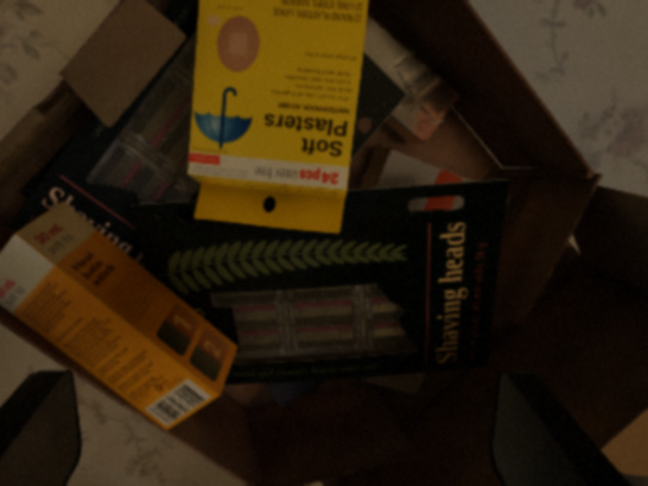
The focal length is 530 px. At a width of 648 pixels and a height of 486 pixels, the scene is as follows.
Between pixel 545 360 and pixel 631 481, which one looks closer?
pixel 631 481

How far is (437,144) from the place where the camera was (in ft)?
1.28

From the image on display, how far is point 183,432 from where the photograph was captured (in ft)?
1.03

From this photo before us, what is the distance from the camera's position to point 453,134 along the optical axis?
1.280 ft

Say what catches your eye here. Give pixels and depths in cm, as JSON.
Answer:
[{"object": "yellow small carton", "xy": [250, 93], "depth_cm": 24.9}, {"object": "orange long carton", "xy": [68, 272], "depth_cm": 25.3}]

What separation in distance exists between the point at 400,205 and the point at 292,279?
0.07 meters

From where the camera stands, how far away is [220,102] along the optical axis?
25.1cm

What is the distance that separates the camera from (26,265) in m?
0.25

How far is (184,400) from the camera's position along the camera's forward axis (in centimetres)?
28.8

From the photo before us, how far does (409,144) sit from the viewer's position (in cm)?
38.5

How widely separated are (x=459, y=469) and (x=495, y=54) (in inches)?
10.40

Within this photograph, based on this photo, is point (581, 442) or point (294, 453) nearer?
point (581, 442)

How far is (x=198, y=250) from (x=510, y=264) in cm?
21.0

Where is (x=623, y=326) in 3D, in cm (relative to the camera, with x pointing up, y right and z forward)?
(-5.4, 19.2, 35.1)

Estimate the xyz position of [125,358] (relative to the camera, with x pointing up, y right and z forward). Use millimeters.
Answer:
(-62, -107, 277)

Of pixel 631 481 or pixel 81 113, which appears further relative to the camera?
pixel 81 113

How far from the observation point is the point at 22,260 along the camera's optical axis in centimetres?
25.0

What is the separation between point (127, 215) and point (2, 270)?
0.234ft
